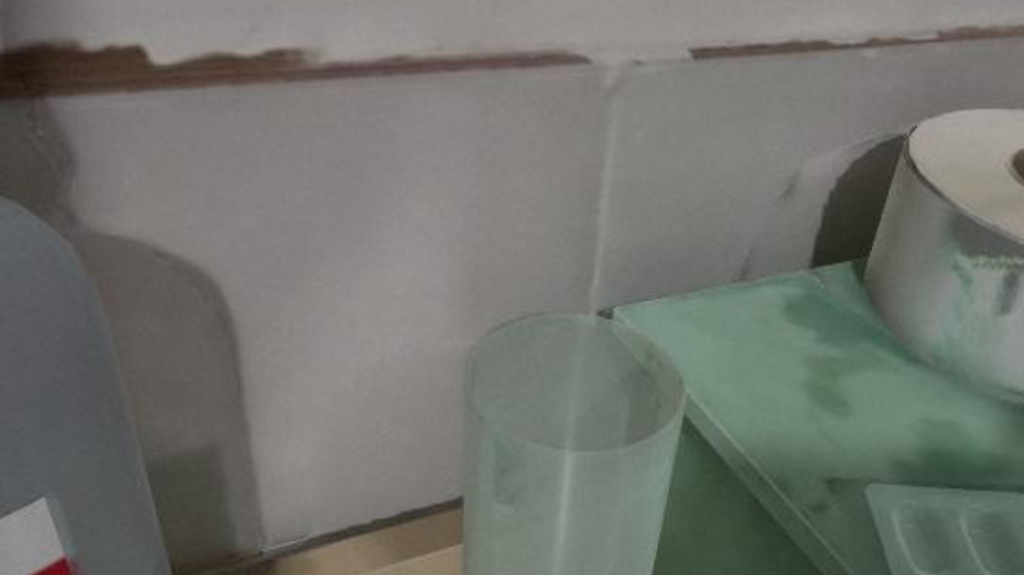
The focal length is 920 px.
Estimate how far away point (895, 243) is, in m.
0.258
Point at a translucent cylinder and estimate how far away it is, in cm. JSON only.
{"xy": [562, 444], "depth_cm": 26.4}
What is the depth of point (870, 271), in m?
0.276
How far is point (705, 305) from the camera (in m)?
0.264
